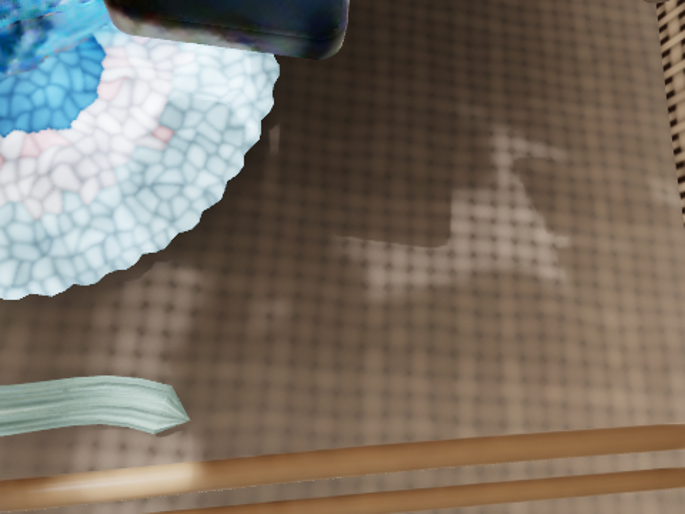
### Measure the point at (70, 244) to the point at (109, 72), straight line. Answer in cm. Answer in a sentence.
My estimate is 7.1cm.

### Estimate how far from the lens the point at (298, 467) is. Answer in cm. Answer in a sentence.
The camera is 18.1cm from the point at (298, 467).

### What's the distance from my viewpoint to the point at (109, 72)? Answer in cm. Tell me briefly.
Depth: 20.4cm.

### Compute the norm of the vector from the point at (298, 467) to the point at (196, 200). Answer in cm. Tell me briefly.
Close to 10.1cm.

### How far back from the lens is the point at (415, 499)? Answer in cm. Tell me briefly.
Somewhere near 18.7cm.

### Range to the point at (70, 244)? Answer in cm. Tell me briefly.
18.2cm from the camera.

